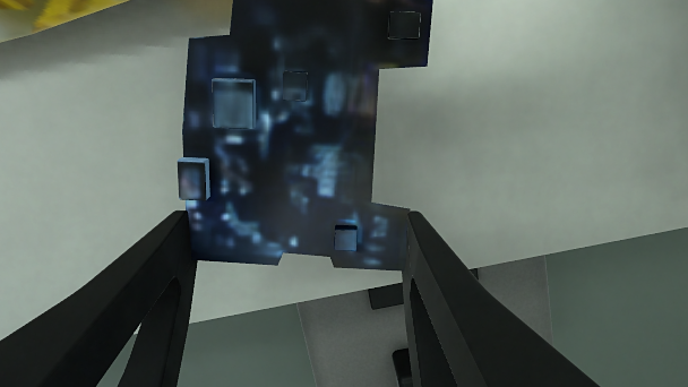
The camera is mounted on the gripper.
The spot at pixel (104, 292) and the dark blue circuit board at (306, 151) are 47mm apart.
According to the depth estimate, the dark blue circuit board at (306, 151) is 100mm from the camera.
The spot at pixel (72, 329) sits 64mm from the camera.
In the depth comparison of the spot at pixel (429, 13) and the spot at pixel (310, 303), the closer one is the spot at pixel (429, 13).
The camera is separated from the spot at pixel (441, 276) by 79mm.
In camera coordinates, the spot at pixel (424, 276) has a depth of 86mm.
